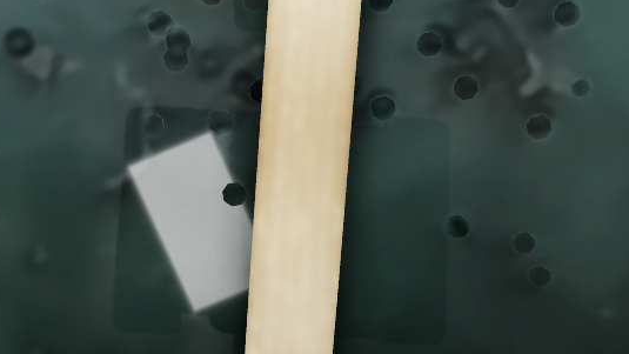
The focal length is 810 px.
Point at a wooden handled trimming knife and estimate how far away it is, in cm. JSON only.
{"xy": [307, 278], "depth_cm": 13.6}
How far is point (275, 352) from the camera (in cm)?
13.7
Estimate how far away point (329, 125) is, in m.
0.133
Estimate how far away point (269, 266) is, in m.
0.136
